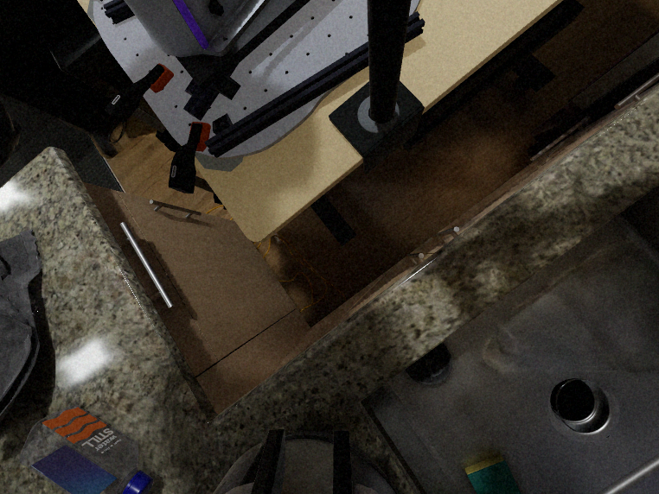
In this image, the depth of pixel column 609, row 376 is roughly 0.491 metres.
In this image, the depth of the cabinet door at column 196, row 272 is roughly 0.715 metres.
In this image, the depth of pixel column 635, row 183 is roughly 0.351 metres.
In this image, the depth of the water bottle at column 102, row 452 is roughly 0.406 metres.
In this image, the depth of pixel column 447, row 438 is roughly 0.523 metres.
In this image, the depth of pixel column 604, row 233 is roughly 0.488 metres.
